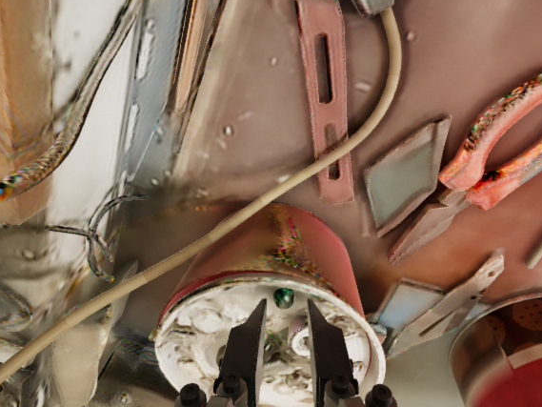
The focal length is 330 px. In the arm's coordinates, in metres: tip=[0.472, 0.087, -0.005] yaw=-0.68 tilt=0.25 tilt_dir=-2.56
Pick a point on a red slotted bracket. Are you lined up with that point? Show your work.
Red slotted bracket: at (313, 5)
Spot straight below the gripper: (287, 297)
Offset right in the picture ≈ 0.008 m
Offset up in the picture ≈ 0.143 m
Picture right, in the arm's axes = (cos(yaw), sin(yaw)) = (cos(-0.68), sin(-0.68)) = (0.778, -0.629)
Picture up, in the arm's axes = (-sin(yaw), cos(yaw)) = (0.629, 0.778)
Move = offset right × picture right + offset up × picture up = 0.008 × (0.778, -0.629) + 0.143 × (0.629, 0.778) = (0.096, 0.106) m
New position = tip + move = (0.472, 0.087) + (0.096, 0.106) = (0.568, 0.193) m
Distance to move = √(0.096² + 0.106²) = 0.143 m
Lined up (within 0.02 m)? 0.143 ≥ 0.02, so no
